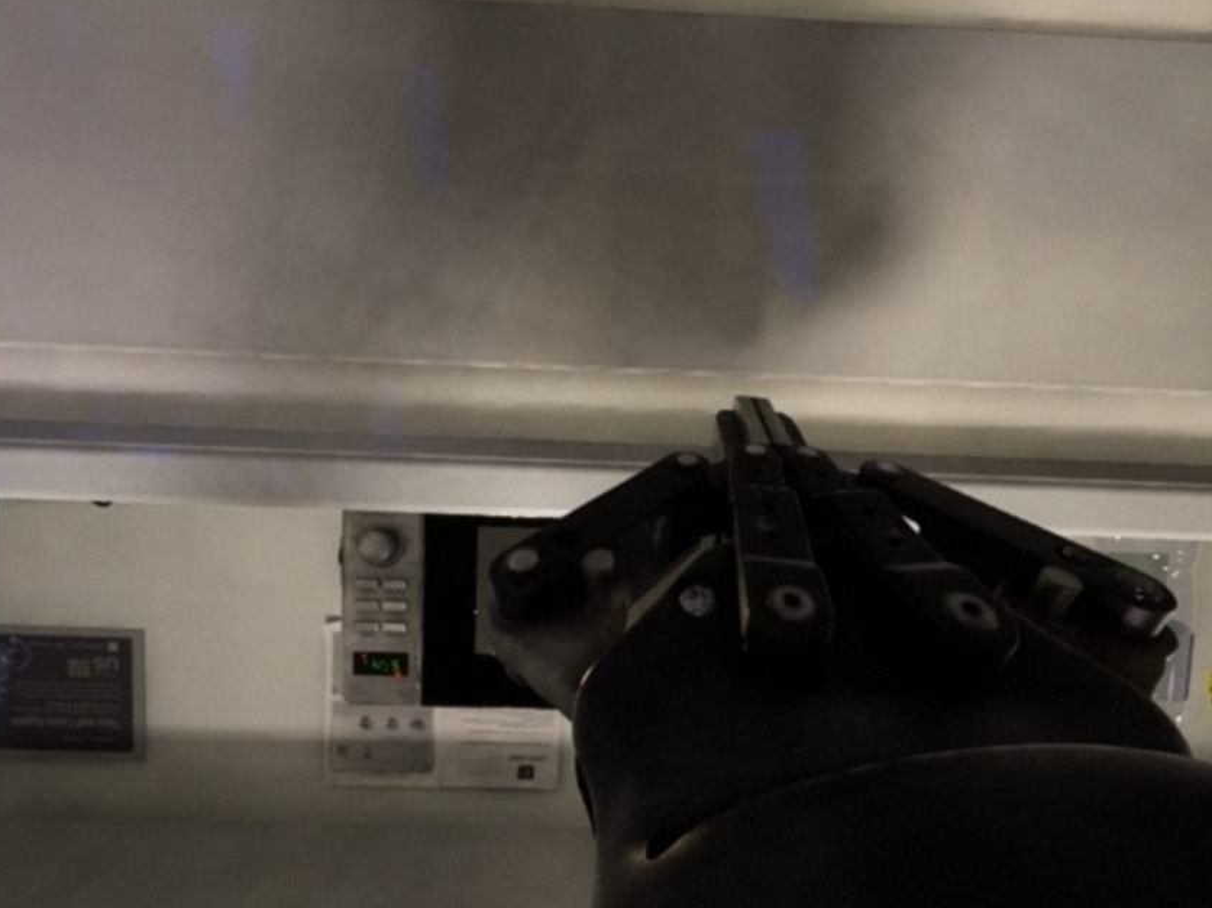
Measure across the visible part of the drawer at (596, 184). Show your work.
Real span ~ 15.3 cm
Endpoints: (589, 370), (604, 7)
Span in pixels = sqrt((604 - 589)**2 + (370 - 7)**2) = 363 px
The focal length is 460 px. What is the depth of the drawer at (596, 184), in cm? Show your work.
Distance = focal length * real span / span in pixels = 460 * 15.3 / 363 = 19.4 cm
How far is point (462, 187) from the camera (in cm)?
19.8
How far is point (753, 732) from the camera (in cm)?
5.8
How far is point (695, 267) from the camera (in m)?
0.202
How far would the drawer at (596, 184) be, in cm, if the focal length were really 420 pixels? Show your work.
Distance = focal length * real span / span in pixels = 420 * 15.3 / 363 = 17.7 cm
